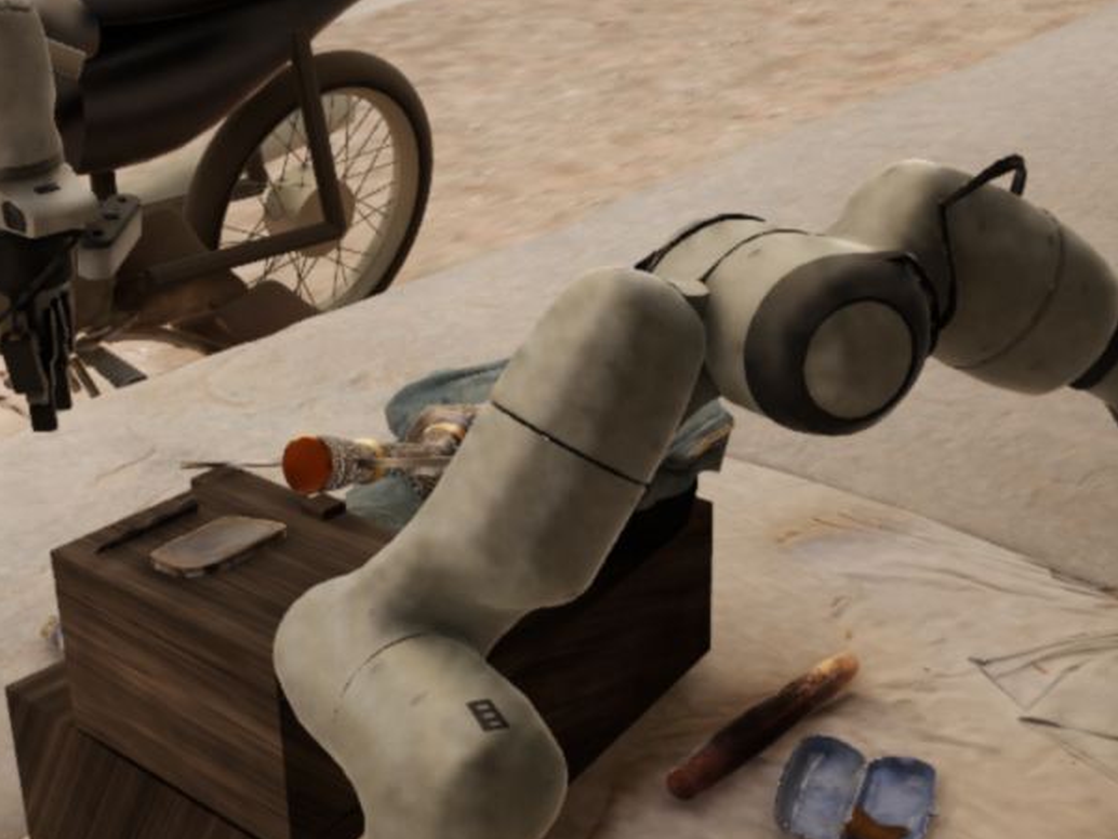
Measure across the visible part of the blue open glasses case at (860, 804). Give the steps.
True size ≈ 12.5 cm
Edges: (779, 784), (929, 822)
Apparent size = sqrt((929 - 779)^2 + (822 - 784)^2) = 155 px
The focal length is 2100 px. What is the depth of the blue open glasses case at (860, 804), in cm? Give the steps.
Depth = focal length * true size / apparent size = 2100 * 12.5 / 155 = 169.4 cm
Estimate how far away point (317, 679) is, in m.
1.30
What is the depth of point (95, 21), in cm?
298.3
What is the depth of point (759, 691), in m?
1.97
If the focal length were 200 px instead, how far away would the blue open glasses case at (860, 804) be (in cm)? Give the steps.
Depth = focal length * true size / apparent size = 200 * 12.5 / 155 = 16.1 cm
